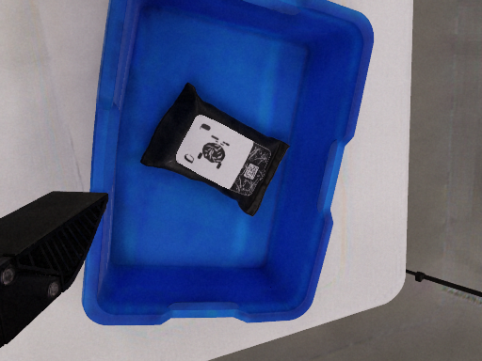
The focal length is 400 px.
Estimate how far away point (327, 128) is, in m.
0.421
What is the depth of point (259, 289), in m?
0.455
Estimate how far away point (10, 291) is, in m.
0.117
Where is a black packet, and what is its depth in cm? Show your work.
Location: (210, 147)
Opposite edges: (160, 120), (272, 177)
Apparent size = √((272 − 160)² + (177 − 120)²) = 126 px
Actual size ≈ 13.2 cm
Depth = focal length × actual size / apparent size = 400 × 13.2 / 126 = 41.9 cm
